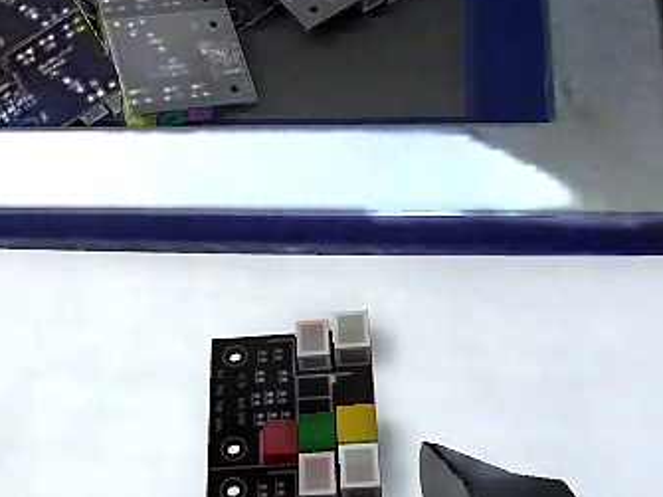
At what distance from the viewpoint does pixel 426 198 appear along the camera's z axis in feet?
0.944

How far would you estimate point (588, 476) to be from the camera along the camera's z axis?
0.254 metres

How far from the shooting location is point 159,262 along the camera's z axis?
299mm

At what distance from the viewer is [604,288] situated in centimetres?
28.3

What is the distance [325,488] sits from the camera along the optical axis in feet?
0.813

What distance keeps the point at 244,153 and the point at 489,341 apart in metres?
0.082

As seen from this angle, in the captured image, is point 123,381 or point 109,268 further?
point 109,268

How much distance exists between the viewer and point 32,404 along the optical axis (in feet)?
0.903

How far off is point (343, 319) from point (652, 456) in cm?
7.4

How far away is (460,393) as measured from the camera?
0.881 ft

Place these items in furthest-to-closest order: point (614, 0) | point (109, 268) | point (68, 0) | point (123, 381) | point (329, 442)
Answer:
point (68, 0) > point (614, 0) > point (109, 268) > point (123, 381) > point (329, 442)

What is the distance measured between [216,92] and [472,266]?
0.318 ft

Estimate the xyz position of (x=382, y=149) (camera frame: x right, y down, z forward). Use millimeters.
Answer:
(13, -26, 300)

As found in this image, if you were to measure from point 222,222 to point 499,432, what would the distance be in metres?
0.088

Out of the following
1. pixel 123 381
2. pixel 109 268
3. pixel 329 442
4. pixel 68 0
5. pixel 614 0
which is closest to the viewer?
pixel 329 442

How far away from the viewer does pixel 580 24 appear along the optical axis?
32.3cm

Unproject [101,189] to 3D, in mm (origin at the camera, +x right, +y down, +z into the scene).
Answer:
(-61, -16, 300)

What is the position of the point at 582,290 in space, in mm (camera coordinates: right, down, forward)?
(61, 10, 283)

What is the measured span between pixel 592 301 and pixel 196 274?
0.324 ft

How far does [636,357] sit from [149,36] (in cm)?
16.8

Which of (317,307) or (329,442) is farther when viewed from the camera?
(317,307)

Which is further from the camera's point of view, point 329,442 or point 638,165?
point 638,165

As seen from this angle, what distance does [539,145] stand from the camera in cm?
29.6
